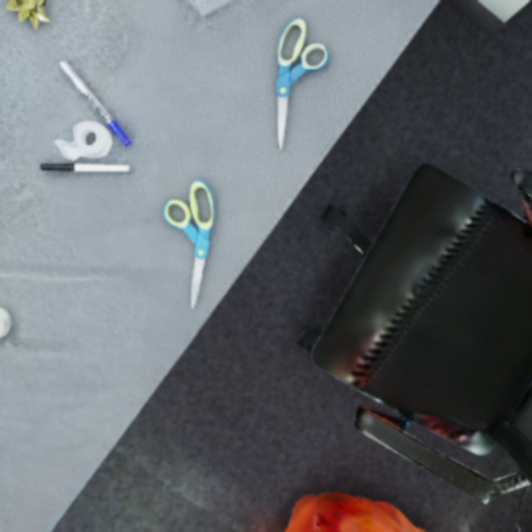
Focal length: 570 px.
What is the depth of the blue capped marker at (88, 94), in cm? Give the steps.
Actual size ≈ 12.1 cm
Edges: (61, 61), (110, 122)
Size in the image = √((110 - 61)² + (122 - 61)²) = 78 px
Distance from the camera = focal length × actual size / size in the image = 570 × 12.1 / 78 = 88.4 cm
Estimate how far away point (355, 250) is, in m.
1.68
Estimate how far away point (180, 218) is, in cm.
93.6
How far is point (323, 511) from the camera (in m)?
1.42
